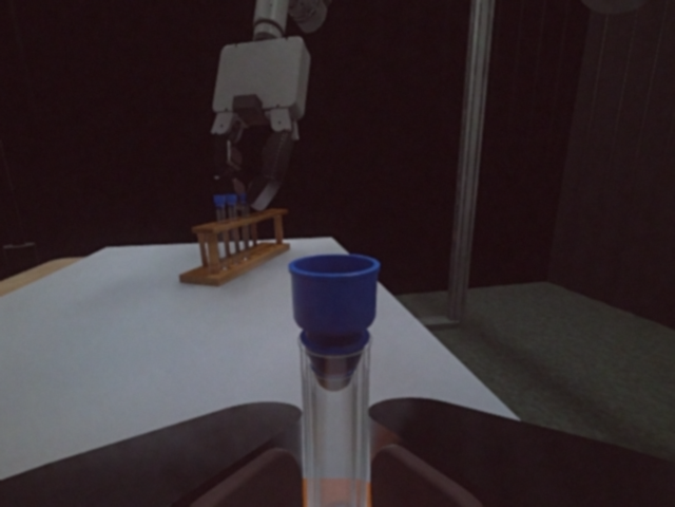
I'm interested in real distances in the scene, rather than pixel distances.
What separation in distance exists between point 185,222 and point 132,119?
0.50 meters

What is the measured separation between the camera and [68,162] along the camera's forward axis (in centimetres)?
144.4

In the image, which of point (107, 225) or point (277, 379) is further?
point (107, 225)

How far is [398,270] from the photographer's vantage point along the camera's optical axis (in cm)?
196.4

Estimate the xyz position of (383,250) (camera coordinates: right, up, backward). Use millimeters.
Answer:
(277, 16, -1923)

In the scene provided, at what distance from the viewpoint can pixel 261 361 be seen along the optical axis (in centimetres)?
26.4

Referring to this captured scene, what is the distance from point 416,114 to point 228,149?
1.52m

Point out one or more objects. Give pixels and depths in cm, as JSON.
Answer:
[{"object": "wooden test tube rack", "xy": [215, 277], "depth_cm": 44.2}, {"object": "blue capped test tube", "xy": [347, 467], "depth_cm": 5.8}]

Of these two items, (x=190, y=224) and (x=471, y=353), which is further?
(x=190, y=224)

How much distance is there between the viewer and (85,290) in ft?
1.42

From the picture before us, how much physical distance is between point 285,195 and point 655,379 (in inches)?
66.98

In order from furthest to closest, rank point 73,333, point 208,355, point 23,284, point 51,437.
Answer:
point 23,284, point 73,333, point 208,355, point 51,437

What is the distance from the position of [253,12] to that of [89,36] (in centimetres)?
69.9

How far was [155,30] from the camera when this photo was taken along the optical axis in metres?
1.39

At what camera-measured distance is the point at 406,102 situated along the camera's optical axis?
1728mm

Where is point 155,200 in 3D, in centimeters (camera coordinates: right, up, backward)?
(-87.4, 25.6, -152.9)

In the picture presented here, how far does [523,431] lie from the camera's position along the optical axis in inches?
2.22

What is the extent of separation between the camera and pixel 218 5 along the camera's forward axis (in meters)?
1.40
